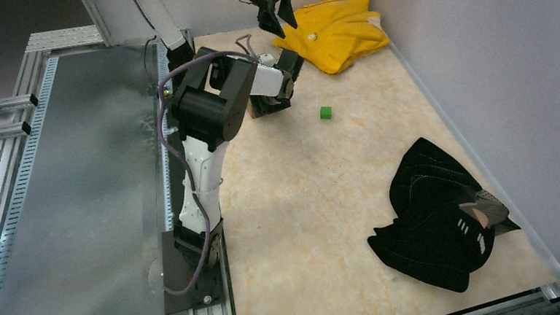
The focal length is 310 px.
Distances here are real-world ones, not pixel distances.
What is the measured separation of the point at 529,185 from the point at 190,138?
79.0 centimetres

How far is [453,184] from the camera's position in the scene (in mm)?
741

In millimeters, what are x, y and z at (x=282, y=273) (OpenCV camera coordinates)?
(6, 261, 686)

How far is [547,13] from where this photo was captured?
0.620 meters

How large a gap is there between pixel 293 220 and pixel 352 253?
0.517 ft

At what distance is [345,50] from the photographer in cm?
105.4

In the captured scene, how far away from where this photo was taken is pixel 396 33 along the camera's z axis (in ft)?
3.733

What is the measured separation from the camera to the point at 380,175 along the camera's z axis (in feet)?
2.722

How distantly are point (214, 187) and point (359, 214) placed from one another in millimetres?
402

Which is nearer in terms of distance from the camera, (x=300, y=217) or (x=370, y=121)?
(x=300, y=217)

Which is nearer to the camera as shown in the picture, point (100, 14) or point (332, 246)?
point (332, 246)

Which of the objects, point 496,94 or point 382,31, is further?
point 382,31

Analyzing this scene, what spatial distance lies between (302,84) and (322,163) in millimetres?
319

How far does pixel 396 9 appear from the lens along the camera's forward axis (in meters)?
1.107

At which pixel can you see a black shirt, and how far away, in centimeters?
(448, 217), 67.2 centimeters

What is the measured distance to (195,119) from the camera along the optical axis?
1.468ft

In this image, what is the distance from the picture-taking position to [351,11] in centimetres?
117.4

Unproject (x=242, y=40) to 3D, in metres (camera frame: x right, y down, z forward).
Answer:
(-0.143, -0.447, 1.170)
